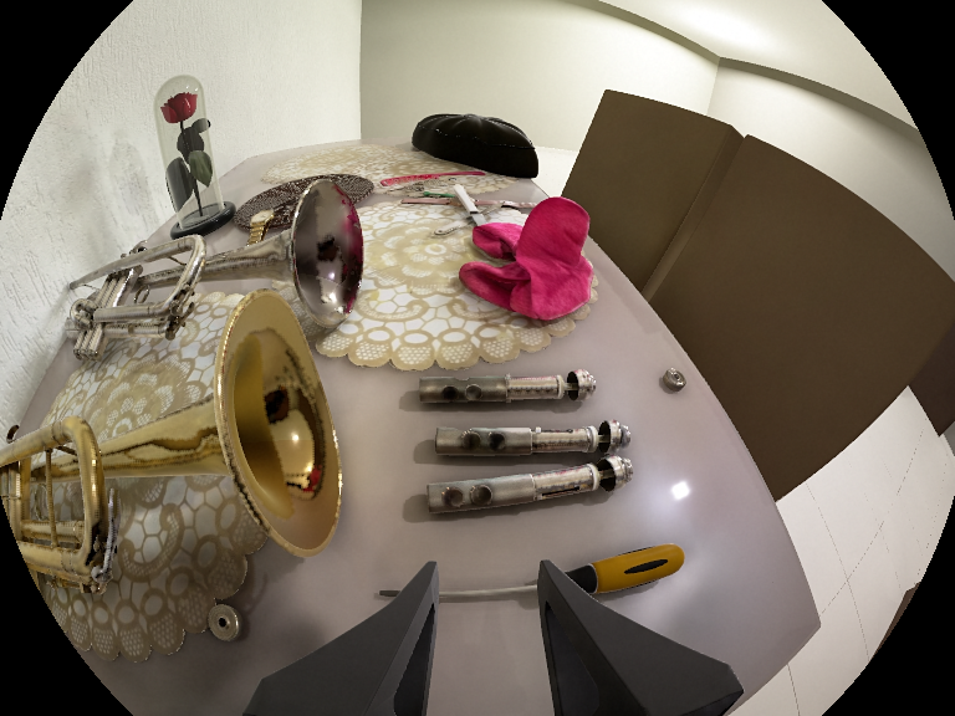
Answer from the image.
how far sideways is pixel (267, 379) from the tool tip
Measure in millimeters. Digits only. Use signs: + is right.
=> -116
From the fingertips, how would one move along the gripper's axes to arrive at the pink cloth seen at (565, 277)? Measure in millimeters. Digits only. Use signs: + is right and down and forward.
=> [76, -113, 220]
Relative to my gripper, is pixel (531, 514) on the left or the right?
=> right
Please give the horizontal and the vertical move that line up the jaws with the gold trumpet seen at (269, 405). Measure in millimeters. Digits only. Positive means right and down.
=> [-119, -36]
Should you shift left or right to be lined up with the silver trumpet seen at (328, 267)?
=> left
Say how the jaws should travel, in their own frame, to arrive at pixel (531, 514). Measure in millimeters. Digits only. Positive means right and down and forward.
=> [27, 29, 78]
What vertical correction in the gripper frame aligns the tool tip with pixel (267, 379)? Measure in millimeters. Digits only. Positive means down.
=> -52
